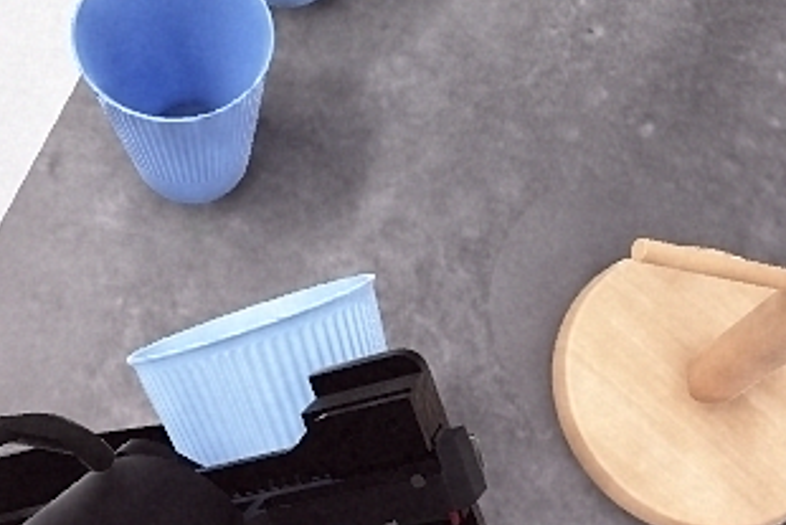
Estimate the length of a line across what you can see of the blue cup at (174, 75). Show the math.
Physical size ≈ 8.3 cm
Edge pixels: (106, 116), (270, 20)
Size in pixels = √((270 - 106)² + (116 - 20)²) = 190 px
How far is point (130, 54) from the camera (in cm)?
48.7
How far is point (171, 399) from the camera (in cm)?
31.1
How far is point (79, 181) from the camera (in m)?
0.525
